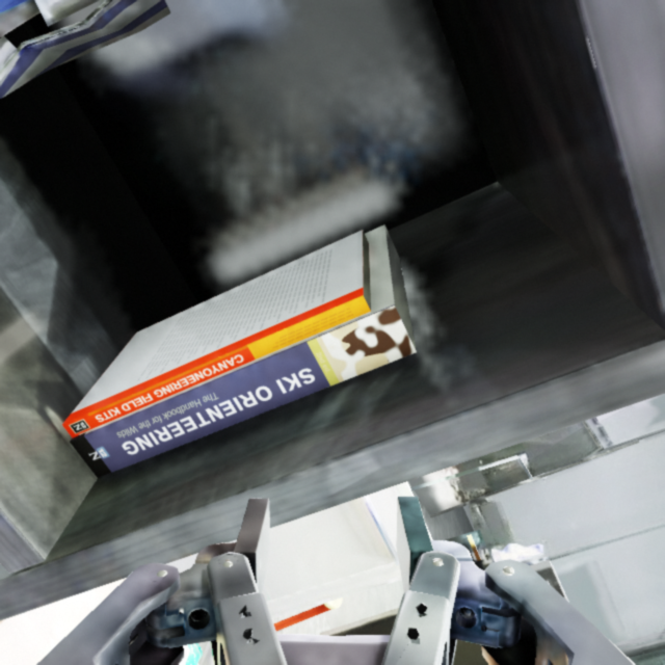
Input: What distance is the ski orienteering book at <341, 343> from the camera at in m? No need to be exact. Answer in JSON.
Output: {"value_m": 0.34}
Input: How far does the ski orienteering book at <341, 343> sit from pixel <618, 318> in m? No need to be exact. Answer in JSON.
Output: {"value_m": 0.15}
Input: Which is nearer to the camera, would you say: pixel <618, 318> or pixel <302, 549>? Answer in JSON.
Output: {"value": "pixel <618, 318>"}
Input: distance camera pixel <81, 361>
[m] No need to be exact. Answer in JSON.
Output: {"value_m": 0.43}
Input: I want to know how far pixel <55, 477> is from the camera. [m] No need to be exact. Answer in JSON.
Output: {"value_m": 0.36}
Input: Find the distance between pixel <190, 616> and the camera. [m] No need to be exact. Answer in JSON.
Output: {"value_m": 0.17}
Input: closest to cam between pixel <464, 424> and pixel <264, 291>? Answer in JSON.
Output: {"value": "pixel <464, 424>"}
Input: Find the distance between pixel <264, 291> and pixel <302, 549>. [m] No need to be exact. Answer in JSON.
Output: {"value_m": 1.73}
